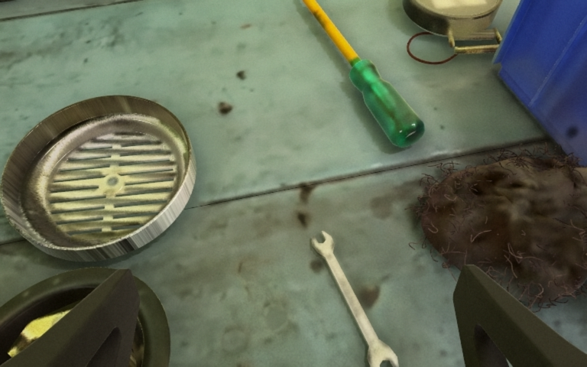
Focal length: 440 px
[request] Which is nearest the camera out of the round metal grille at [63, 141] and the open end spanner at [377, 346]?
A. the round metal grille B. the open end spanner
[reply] B
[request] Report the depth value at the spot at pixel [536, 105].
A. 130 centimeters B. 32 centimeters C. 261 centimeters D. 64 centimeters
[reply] B
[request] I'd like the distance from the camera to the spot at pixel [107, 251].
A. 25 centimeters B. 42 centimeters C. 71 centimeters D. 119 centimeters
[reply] A
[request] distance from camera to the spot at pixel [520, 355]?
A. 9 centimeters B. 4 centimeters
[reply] A
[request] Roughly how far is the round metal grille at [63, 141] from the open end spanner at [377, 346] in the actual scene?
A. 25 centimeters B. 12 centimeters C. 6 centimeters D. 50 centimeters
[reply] A
